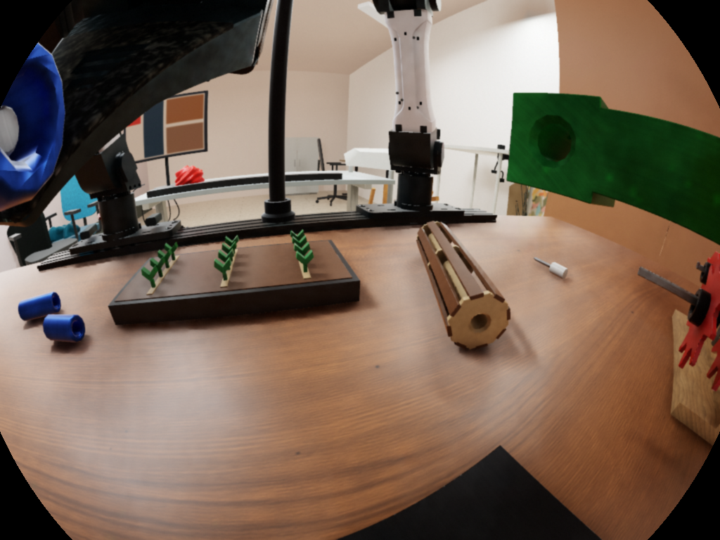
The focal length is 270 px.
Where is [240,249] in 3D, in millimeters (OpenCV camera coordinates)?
(-124, -22, 264)

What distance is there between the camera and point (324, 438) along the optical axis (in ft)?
0.351

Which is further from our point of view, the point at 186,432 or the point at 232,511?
the point at 186,432

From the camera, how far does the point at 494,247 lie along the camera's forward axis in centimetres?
36.7

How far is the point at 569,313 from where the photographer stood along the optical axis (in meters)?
0.204

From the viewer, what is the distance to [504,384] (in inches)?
5.35

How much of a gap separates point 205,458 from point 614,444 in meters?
0.209

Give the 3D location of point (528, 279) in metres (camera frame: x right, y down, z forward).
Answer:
(0.193, 0.011, 0.271)

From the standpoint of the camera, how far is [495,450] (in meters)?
0.076

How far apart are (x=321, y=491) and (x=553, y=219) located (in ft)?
2.855

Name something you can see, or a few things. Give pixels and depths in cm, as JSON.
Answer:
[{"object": "roller", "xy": [463, 318], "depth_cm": 15.6}, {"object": "spacer", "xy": [76, 324], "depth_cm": 13.1}, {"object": "tray", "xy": [157, 291], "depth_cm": 17.5}]

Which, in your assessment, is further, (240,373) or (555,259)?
(555,259)

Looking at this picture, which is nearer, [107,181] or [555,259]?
[107,181]

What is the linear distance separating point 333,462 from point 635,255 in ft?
2.488

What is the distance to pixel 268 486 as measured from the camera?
0.266 ft

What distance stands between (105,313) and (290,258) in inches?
7.50

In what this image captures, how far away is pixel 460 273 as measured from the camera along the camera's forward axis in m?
0.177

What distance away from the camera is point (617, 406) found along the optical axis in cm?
10.1
